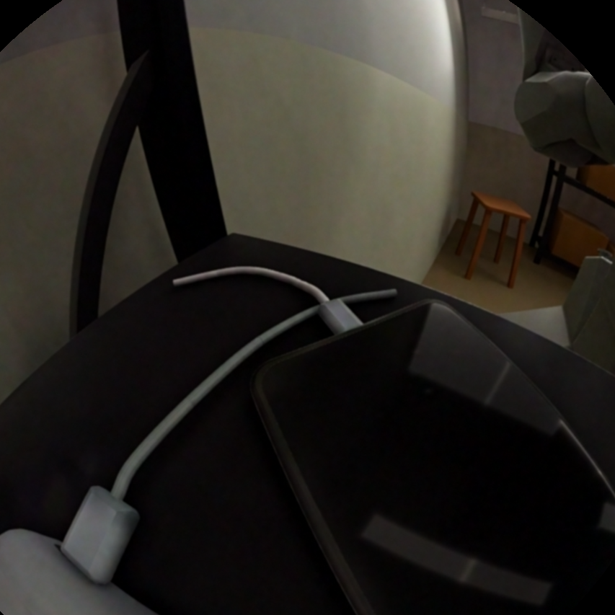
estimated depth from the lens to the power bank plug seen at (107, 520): 3.4 centimeters
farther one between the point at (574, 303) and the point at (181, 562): the point at (574, 303)
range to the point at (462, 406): 6.3 centimeters
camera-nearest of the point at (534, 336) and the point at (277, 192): the point at (534, 336)
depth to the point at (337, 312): 10.0 centimeters
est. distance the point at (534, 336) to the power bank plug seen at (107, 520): 16.2 centimeters
